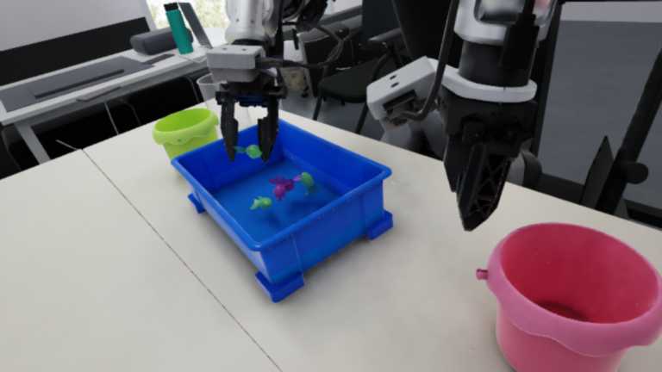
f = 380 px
distance camera to the green toy fish located at [305, 180] (m):
0.553
pixel [7, 195] distance from lens (m):
0.763
pixel [157, 182] depth estimate (m):
0.713
camera-to-pixel [407, 152] distance (m):
0.667
pixel [273, 242] distance from viewpoint (m):
0.386
